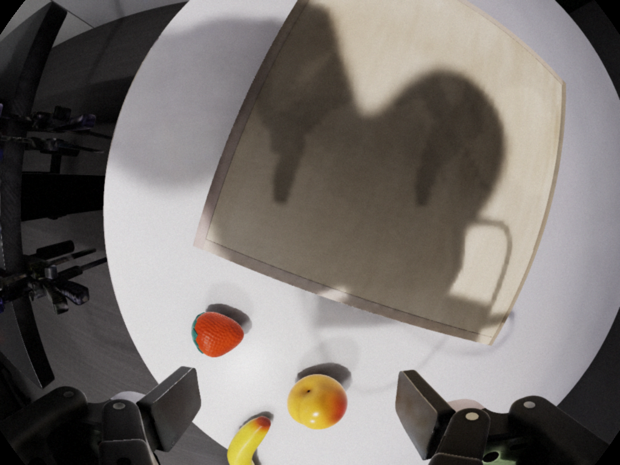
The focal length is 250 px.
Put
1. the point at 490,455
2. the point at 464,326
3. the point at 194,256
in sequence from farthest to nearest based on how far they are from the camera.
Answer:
1. the point at 194,256
2. the point at 464,326
3. the point at 490,455

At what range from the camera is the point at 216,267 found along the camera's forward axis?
0.745 ft

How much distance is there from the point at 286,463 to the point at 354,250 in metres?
0.37

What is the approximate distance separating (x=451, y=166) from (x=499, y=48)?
0.14 metres

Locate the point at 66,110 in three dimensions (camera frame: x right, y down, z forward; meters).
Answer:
(-0.275, -0.138, 0.167)

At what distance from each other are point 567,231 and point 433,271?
0.887 feet

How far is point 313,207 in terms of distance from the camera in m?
0.17

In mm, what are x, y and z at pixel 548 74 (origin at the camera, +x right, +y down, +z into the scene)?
(248, -164, 141)

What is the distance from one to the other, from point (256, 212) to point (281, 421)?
27.0 centimetres

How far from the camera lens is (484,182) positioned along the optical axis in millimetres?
161

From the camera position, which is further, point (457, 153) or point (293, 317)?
point (293, 317)

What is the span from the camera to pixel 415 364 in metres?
0.24

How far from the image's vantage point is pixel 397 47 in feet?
0.48

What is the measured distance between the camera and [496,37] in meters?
0.14

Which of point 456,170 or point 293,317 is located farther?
point 293,317

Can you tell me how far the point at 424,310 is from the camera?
17.7 centimetres

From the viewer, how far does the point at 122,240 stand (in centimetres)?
22.3
